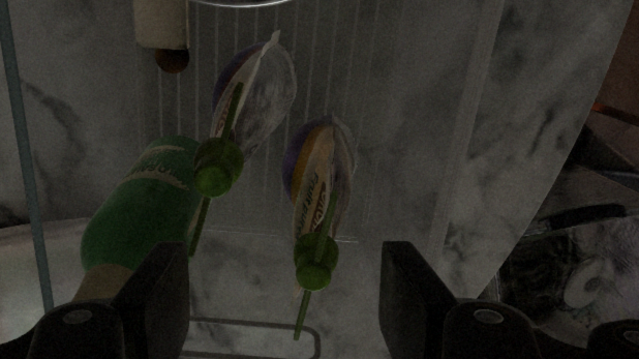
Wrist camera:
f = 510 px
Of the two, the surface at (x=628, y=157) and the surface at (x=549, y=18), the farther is the surface at (x=628, y=157).
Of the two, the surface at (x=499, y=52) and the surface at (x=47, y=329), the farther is the surface at (x=499, y=52).
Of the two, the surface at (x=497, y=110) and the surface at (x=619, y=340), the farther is the surface at (x=497, y=110).
